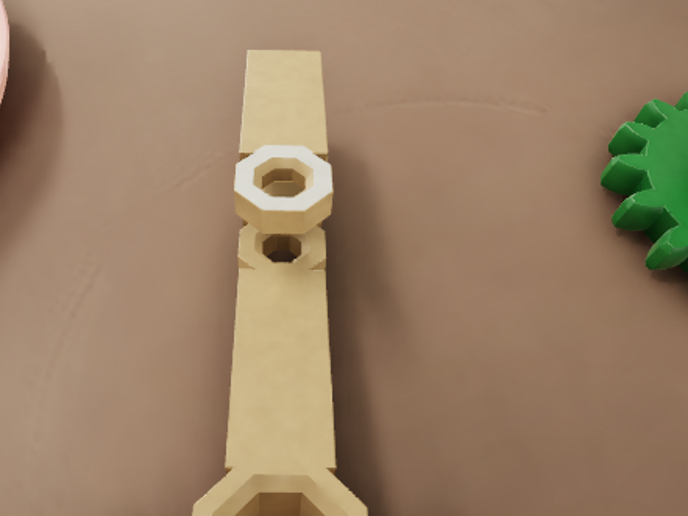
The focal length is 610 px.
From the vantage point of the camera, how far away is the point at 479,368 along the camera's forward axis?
168 millimetres

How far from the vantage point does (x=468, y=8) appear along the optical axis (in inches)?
10.10

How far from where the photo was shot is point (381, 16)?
0.817ft

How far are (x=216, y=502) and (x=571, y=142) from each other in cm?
17.0

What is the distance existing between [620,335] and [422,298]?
2.17 inches

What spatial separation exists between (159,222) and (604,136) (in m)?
0.155

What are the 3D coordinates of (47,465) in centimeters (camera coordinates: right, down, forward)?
(-7.3, 5.1, 14.1)

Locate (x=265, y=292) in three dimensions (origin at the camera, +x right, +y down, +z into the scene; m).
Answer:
(-0.020, 0.008, 0.148)

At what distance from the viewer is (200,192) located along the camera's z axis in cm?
19.1

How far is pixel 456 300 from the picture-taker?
0.179 meters

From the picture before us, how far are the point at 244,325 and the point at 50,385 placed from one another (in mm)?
57

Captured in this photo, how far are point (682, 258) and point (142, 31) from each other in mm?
202

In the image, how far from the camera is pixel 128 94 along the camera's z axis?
0.212 metres

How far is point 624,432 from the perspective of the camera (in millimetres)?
163

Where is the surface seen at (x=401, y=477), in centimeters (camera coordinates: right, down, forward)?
(1.3, 5.3, 15.0)

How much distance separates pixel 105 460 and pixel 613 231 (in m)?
0.163

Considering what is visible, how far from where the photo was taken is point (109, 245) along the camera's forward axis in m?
0.177

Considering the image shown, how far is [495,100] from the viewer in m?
0.227
